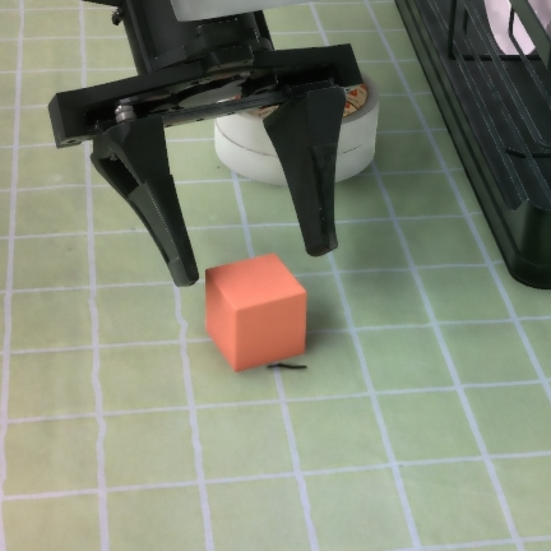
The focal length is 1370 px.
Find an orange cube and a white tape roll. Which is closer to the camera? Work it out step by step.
Orange cube: pixel (239, 299), depth: about 59.6 cm
White tape roll: pixel (257, 168), depth: about 74.4 cm
Compare the depths: 59.6 < 74.4
Closer: orange cube
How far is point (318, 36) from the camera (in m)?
0.910
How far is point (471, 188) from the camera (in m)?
0.754
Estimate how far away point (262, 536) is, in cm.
52.7
